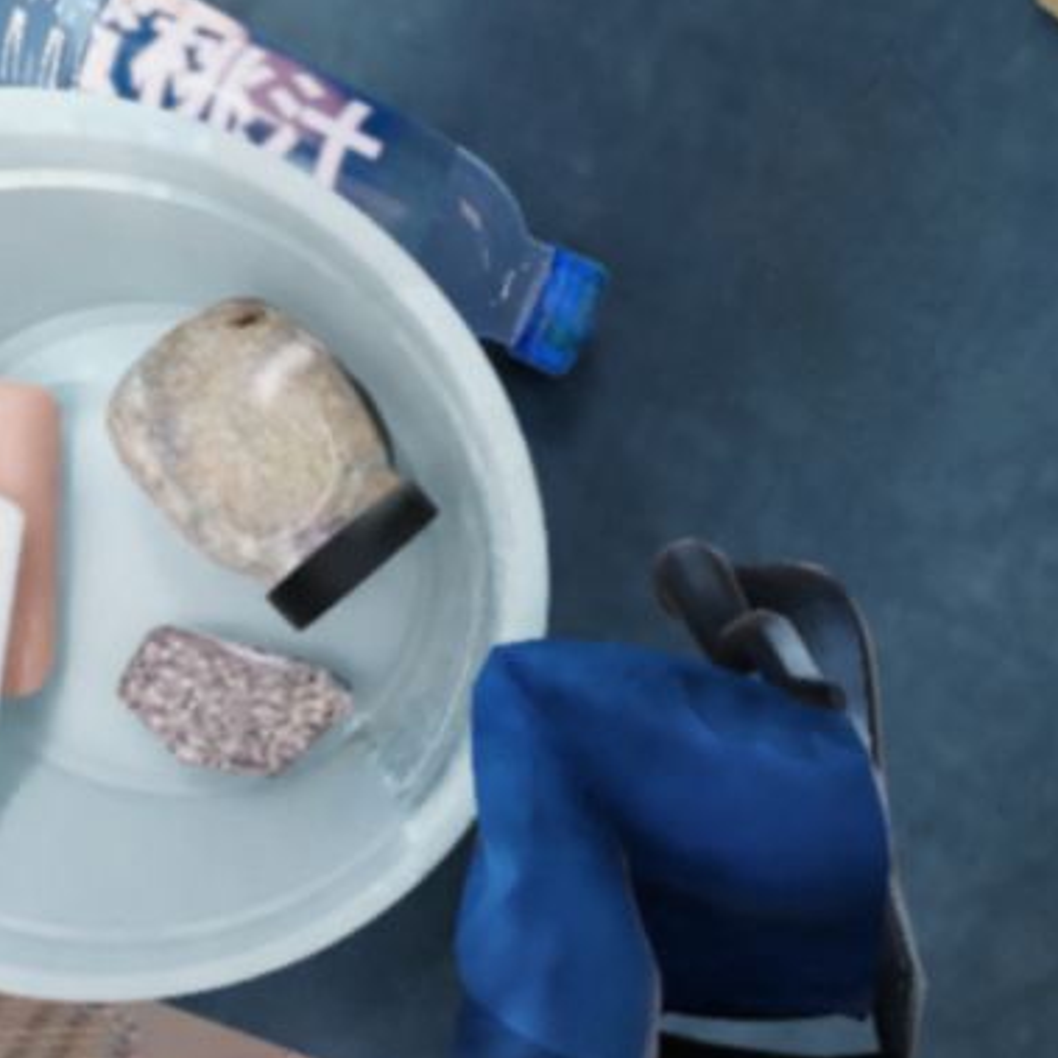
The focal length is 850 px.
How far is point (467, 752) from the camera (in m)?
0.274
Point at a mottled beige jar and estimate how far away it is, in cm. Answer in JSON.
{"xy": [283, 478], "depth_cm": 26.5}
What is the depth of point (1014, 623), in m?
0.381
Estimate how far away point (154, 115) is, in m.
0.216
